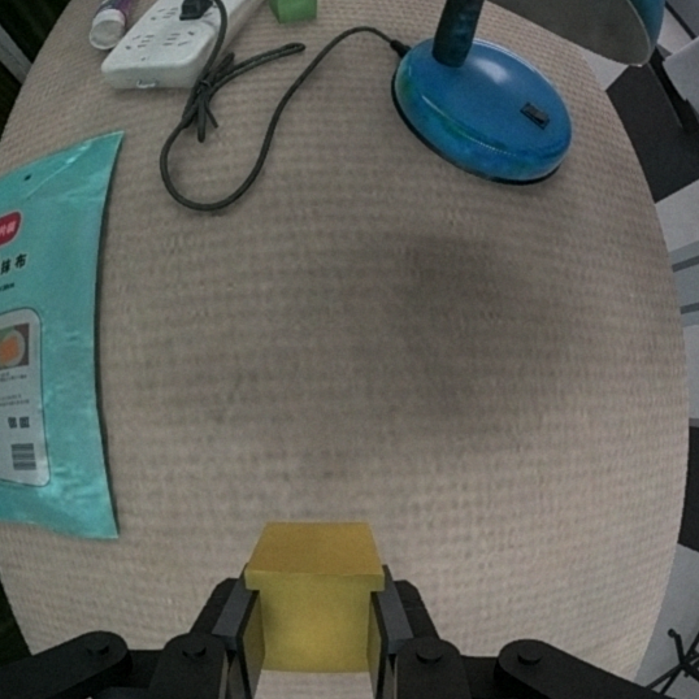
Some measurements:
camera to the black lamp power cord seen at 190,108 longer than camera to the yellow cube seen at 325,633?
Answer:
Yes
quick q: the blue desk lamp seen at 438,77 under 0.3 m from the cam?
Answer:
Yes
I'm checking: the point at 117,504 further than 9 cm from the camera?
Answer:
Yes
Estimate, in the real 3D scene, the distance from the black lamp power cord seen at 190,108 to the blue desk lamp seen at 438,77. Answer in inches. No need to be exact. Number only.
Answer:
7
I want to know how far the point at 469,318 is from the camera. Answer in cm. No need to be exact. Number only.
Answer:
21
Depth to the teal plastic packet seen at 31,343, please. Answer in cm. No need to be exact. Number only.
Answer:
16
